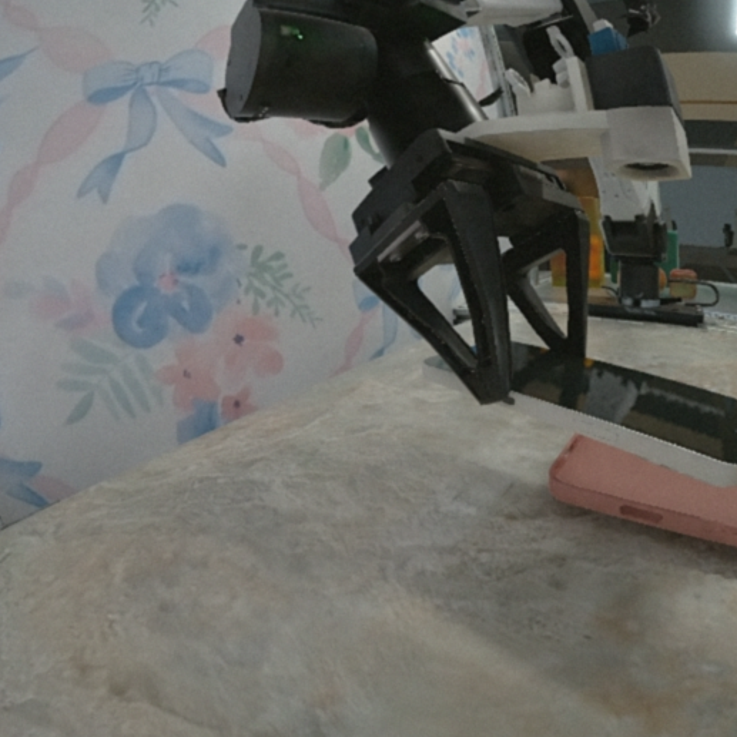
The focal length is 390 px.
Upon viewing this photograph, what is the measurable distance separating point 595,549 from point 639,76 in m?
0.181

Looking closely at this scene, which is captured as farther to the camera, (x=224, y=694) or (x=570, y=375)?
(x=570, y=375)

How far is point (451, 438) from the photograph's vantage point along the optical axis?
24.1cm

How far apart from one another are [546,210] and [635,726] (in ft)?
0.679

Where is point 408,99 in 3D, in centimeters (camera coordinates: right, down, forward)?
(1.8, -13.1, 15.4)

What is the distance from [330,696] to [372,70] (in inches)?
9.87

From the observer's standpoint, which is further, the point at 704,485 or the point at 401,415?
the point at 401,415

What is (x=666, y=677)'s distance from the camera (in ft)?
0.214

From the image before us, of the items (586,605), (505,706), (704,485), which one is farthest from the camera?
(704,485)

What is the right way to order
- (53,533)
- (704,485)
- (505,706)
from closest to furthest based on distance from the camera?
(505,706) → (704,485) → (53,533)

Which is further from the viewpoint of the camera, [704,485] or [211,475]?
[211,475]

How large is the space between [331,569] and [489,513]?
0.078 meters

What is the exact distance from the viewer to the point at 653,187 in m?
0.837

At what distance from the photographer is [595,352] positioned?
0.345 m

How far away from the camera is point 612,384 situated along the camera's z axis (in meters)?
0.138

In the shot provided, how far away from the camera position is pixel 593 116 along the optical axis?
0.320ft

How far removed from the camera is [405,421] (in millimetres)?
275

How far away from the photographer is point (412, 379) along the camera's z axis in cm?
35.2

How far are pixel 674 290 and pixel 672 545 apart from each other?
63.7 centimetres

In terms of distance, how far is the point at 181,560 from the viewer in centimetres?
16.1

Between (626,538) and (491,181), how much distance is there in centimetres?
16.5

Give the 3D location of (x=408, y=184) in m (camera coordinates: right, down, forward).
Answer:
(0.015, -0.071, 0.137)

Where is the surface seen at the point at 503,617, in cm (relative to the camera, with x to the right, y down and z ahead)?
(4.8, 8.8, 11.0)
